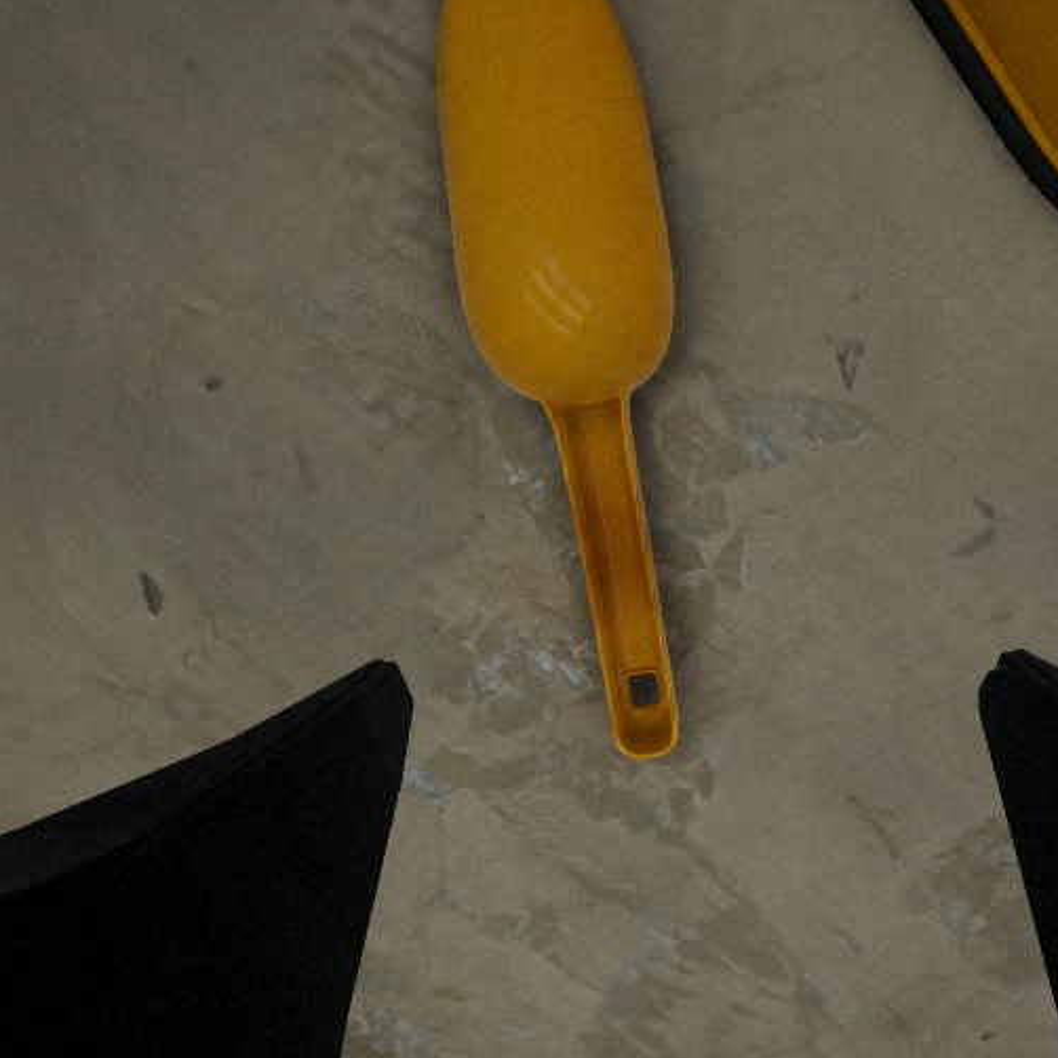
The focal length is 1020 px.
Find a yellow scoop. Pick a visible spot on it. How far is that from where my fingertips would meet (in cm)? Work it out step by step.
Where the fingertips would meet: pixel (688, 653), depth ≈ 14.4 cm
Yellow scoop: pixel (599, 312), depth ≈ 26.1 cm
Forward = object depth - fingertip depth = 26.1 - 14.4 = 11.7 cm
Right of the fingertips ≈ -2.1 cm
Down from the fingertips ≈ -8.1 cm
Distance = √(forward² + right² + down²) = √(11.7² + (-2.1)² + (-8.1)²) = 14.4 cm
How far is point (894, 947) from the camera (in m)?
0.392
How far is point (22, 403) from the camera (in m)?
0.317
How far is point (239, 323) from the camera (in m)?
0.307
